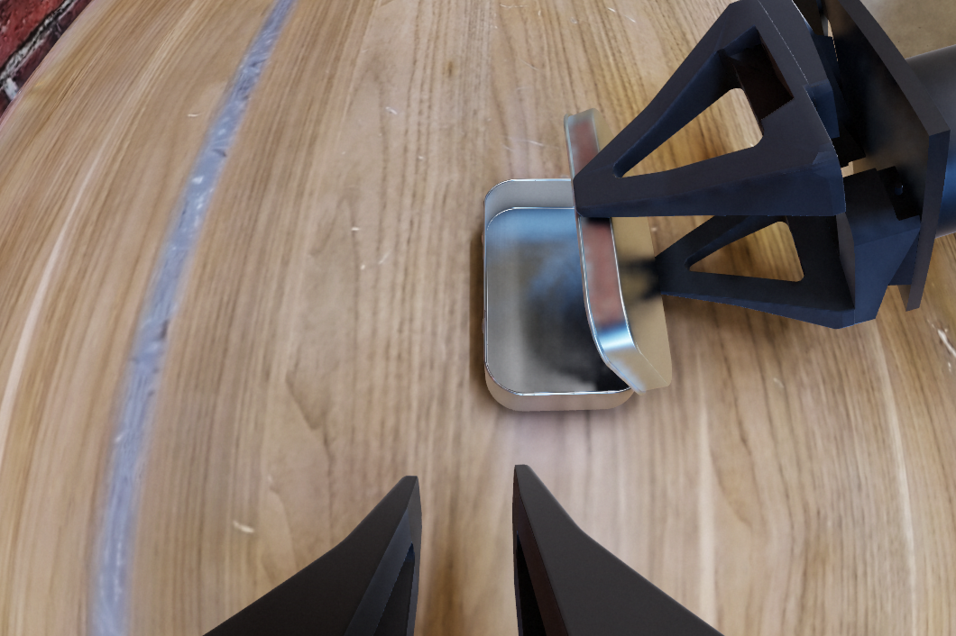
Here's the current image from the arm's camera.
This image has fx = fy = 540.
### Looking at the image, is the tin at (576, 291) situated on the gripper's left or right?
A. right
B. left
A.

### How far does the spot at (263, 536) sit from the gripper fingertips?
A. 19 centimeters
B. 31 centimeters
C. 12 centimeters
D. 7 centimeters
C.

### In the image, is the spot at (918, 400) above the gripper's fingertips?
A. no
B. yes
B.

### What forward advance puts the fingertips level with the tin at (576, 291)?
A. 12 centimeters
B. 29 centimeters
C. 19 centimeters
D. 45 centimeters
A.

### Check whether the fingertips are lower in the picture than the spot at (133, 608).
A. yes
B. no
B.

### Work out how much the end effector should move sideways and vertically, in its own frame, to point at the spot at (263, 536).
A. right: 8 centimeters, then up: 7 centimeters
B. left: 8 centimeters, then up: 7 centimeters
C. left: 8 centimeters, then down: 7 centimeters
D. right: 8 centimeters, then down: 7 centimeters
C.

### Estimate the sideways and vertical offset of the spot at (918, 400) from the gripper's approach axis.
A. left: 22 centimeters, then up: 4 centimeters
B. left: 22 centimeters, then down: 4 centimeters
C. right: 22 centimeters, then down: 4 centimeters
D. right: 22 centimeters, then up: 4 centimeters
C.

